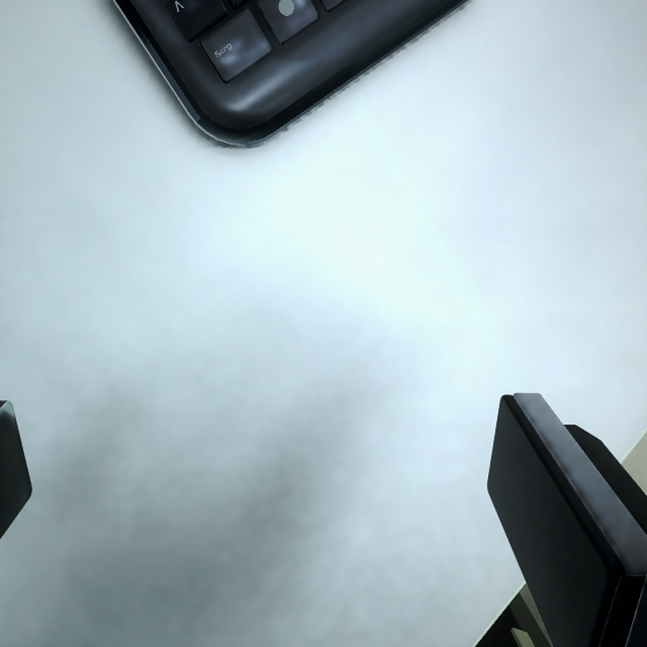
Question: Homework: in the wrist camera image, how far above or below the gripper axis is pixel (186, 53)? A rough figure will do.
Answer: 8cm up

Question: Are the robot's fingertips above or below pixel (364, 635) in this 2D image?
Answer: above

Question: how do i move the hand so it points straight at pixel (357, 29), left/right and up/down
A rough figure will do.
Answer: 3cm right / 9cm up

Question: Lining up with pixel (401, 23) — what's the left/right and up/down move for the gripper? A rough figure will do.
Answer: 4cm right / 9cm up

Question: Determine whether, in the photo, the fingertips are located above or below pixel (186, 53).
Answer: below

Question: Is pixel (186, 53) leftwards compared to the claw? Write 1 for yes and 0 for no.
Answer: 1

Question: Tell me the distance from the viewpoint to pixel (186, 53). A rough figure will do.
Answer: ~21cm

